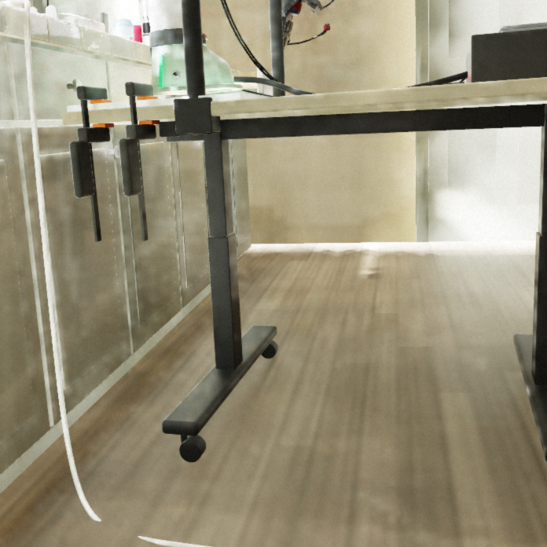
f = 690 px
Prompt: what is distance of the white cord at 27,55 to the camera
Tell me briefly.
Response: 3.9 feet, roughly.

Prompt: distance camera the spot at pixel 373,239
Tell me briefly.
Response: The depth is 12.8 feet.

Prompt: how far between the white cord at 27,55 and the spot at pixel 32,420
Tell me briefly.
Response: roughly 2.2 feet

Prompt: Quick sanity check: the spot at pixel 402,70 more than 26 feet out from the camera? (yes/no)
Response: No.

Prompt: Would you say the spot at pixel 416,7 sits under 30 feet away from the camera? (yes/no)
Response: Yes.

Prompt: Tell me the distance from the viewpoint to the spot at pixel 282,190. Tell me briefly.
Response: 12.9 feet from the camera.

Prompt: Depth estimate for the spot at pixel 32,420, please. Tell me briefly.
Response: About 4.3 feet.

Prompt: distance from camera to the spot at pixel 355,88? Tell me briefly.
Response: Its depth is about 12.3 feet.

